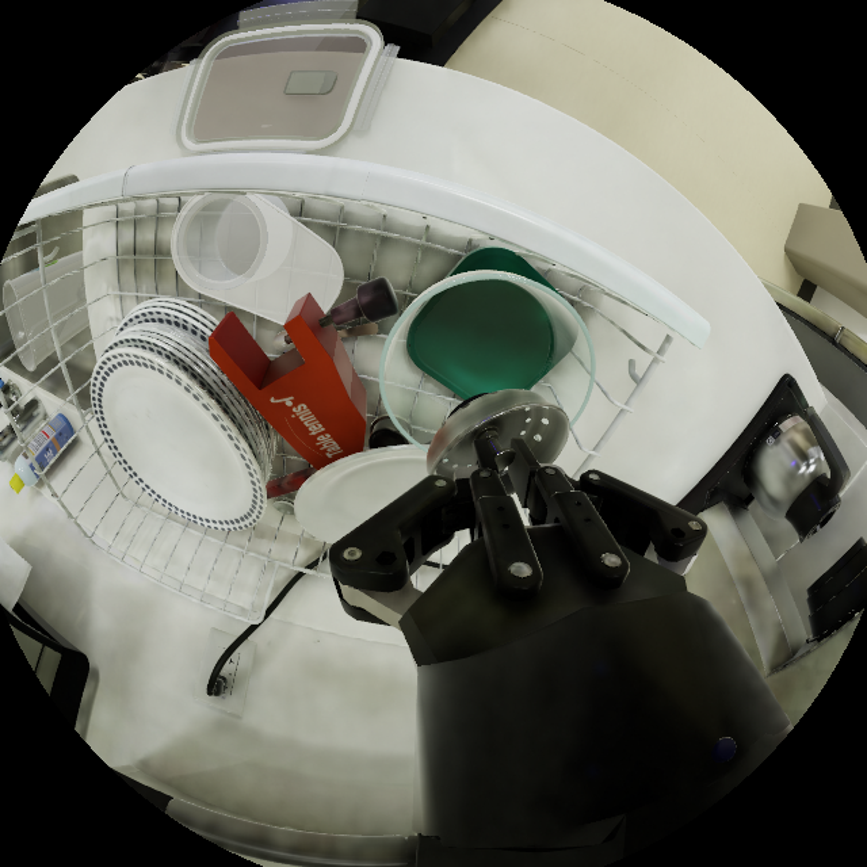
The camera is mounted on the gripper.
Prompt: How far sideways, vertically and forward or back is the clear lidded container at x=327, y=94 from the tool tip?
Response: Left 0.12 m, then up 0.27 m, then forward 0.07 m.

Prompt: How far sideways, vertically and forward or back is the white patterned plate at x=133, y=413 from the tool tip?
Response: Left 0.37 m, then up 0.00 m, then forward 0.08 m.

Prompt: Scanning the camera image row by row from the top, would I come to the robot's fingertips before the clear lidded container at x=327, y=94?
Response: No.

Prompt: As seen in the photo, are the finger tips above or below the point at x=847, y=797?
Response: Above.

